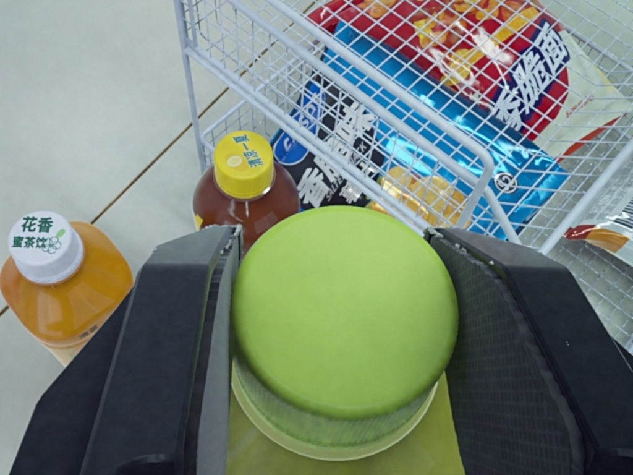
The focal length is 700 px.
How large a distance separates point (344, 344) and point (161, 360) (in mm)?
29

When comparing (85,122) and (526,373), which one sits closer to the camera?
(526,373)

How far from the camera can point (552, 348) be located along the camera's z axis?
6.4cm

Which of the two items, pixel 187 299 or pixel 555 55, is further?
pixel 555 55

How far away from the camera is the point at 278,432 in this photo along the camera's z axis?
3.74 inches

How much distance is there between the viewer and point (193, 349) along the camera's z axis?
6.2 centimetres

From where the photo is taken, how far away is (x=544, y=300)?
70mm

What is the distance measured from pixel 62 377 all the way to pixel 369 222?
4.3cm

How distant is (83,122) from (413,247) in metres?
0.495

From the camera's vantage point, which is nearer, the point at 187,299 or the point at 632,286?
the point at 187,299

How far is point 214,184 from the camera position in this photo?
0.360 m

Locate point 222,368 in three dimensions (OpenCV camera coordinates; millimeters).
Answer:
(-10, 14, 77)

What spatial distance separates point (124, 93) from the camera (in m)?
0.553

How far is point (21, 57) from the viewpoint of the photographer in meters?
0.562

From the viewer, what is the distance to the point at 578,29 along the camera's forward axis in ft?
2.014

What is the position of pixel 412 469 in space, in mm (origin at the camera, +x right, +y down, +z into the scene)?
(15, 35, 106)

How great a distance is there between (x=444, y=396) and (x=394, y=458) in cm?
1.3
